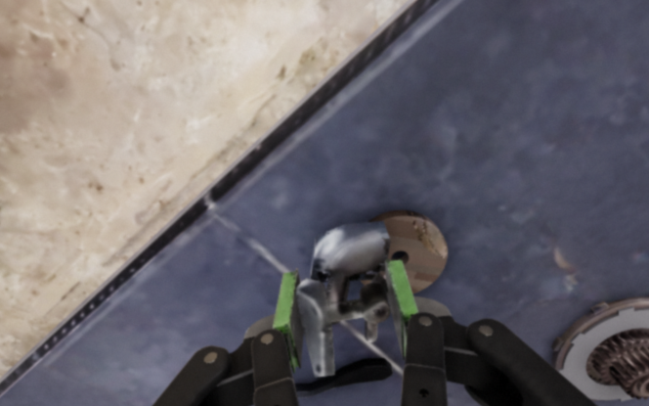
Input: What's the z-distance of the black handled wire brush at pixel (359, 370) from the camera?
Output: About 263 millimeters from the camera.
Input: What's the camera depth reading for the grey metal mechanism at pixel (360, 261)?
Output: Approximately 178 millimeters.
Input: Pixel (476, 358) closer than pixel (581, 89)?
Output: Yes.
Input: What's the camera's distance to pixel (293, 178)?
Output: The depth is 208 millimeters.
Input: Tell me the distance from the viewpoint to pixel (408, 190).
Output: Roughly 210 millimeters from the viewpoint.
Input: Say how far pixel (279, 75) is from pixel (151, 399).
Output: About 330 millimeters.
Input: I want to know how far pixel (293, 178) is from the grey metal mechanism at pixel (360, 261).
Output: I'd say 68 millimeters.
